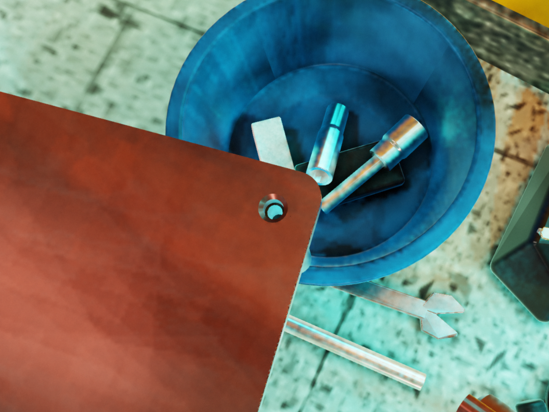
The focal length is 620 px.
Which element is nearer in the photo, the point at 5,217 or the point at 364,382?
the point at 5,217

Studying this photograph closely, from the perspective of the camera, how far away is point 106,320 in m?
0.261

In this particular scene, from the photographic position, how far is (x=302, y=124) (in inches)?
21.76

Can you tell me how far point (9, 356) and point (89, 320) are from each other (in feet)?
0.122

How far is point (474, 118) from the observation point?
1.480 ft

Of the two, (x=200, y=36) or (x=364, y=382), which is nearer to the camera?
(x=364, y=382)

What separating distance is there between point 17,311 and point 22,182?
0.190 feet

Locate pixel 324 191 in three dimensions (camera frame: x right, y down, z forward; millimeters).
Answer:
(42, -12, 516)

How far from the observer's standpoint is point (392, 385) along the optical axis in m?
0.495

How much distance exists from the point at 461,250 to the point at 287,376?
0.178 meters

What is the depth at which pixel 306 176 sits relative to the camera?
0.267 m

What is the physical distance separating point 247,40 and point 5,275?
0.996ft

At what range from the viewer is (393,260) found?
427 millimetres

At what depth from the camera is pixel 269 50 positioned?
0.529 m

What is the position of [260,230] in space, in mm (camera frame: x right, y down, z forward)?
(-6, 11, 263)

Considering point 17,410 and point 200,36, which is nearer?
point 17,410

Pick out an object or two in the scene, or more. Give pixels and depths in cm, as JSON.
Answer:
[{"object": "big spanner", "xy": [390, 298], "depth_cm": 50.6}, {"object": "deep socket", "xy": [330, 134], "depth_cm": 51.1}]

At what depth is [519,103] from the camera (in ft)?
1.777
